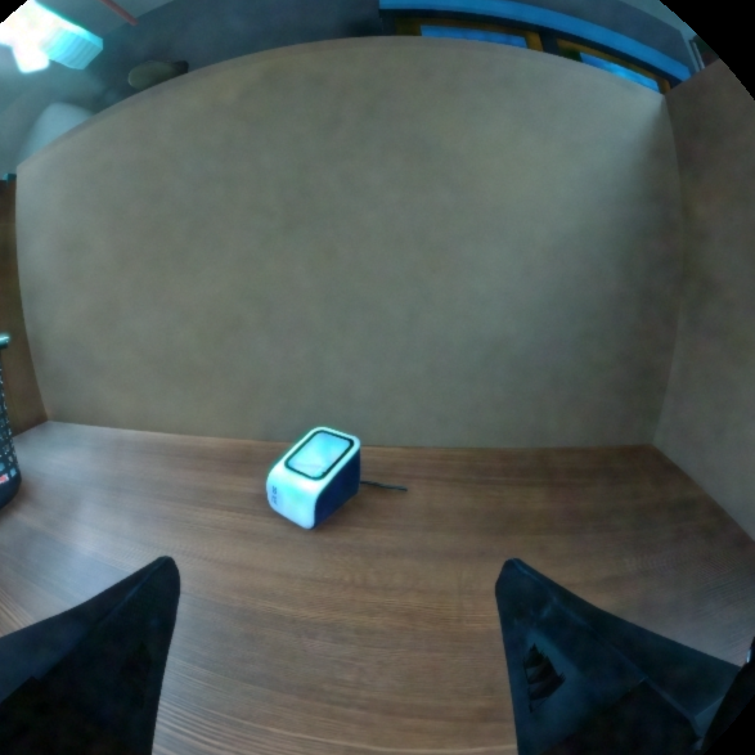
Point x=266, y=603, left of the hand or right of it?
=> left
Tell me how much farther the gripper must advance to line up with point x=645, y=578. Use metres. Digits only.
=> 0.106
From the tips of the fingers, how far is it to the white electronic gadget at x=329, y=473 (metres)? Digits only.
=> 0.335
With 0.091 m more along my pointing direction, would I still be short of point x=266, y=603? True or false?
=> true
What two moves in the plane at right angles to the fingers would put the TCP in line with point x=645, y=578 (metres)? Digits only. Positive means left and down.
=> (-0.352, +0.202)
Please tell me the depth of point x=392, y=691 as seen from the camera. Use metres. Digits only.
=> 0.209
Is the tool tip left of point x=392, y=691? True or false?
=> true
Which vertical way does the arm shift, in its camera's picture, to aim straight at point x=392, y=691?
=> down
